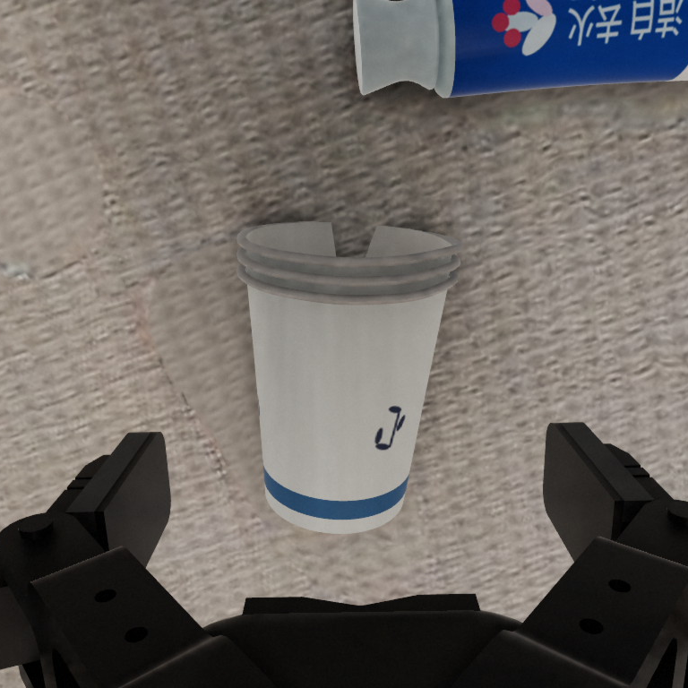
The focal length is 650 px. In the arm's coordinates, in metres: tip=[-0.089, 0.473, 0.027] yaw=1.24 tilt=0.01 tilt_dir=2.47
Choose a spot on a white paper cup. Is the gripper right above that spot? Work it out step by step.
White paper cup: at (358, 437)
Going straight down, the gripper lands at: (351, 386)
Gap right in the picture ≈ 0.002 m
Gap up in the picture ≈ -0.018 m
Picture right, in the arm's axes = (cos(yaw), sin(yaw)) = (cos(1.24), sin(1.24)) = (0.325, 0.946)
Picture up, in the arm's axes = (-sin(yaw), cos(yaw)) = (-0.946, 0.325)
Move = gap right · picture right + gap up · picture up = 0.002 · (0.325, 0.946) + (-0.018) · (-0.946, 0.325) = (0.018, -0.004) m
Target = tip + move = (-0.089, 0.473) + (0.018, -0.004) = (-0.071, 0.469) m
Length of the move = √(0.018² + (-0.004)²) = 0.018 m
Lined up (within 0.02 m)? 0.018 < 0.02, so yes
